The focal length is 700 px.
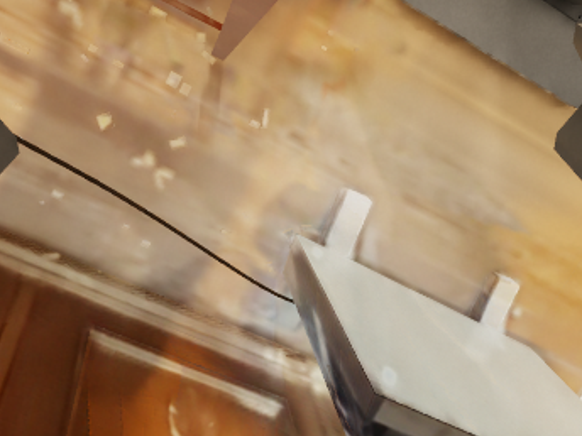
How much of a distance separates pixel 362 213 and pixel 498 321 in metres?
0.356

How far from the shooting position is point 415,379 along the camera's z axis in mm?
817

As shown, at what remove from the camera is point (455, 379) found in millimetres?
899

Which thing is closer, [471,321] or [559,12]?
[559,12]

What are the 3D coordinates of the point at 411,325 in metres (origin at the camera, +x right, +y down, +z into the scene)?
(0.179, 0.159, 1.025)

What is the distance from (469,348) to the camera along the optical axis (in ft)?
3.529

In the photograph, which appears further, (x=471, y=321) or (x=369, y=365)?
(x=471, y=321)

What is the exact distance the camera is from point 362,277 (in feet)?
3.708

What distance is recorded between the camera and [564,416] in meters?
1.009

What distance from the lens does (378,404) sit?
72.1 centimetres

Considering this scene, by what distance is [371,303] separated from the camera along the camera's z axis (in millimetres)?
1018

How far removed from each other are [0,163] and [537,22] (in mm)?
1155

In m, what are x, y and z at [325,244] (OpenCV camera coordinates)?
(0.060, 0.045, 1.196)

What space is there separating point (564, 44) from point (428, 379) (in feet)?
2.085

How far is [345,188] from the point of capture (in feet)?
3.928

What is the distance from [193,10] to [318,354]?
20.77 inches

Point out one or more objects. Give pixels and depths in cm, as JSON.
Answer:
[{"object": "pale grey rectangular panel", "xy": [467, 369], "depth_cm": 97.0}]

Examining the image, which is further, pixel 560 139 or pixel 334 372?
pixel 334 372
